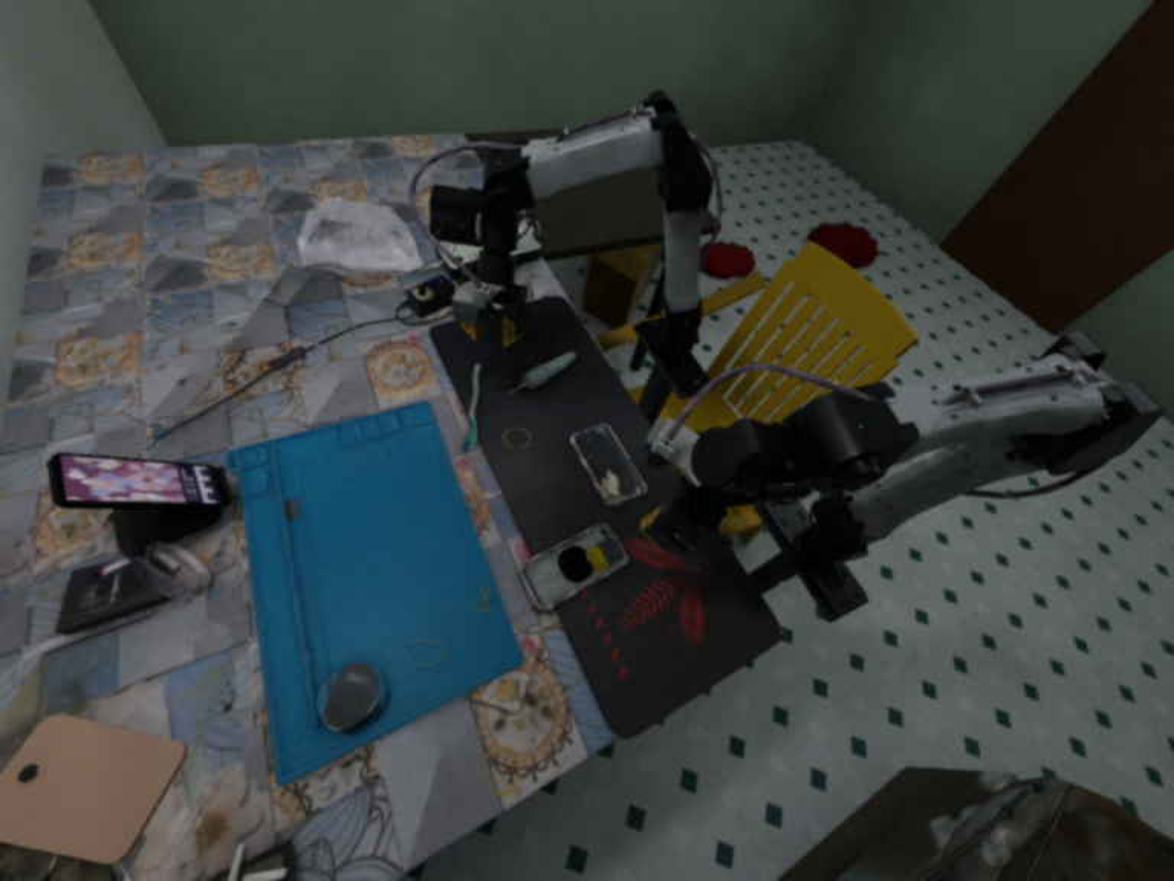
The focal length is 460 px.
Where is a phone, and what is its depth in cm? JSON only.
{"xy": [147, 482], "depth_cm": 56.8}
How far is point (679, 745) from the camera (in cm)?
121.7
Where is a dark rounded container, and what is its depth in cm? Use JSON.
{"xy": [352, 696], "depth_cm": 53.8}
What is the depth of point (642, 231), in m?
1.230
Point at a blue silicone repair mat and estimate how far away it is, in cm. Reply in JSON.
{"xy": [361, 531], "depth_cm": 67.0}
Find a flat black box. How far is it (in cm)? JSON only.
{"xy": [95, 586], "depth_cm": 56.6}
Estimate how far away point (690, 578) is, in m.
0.708
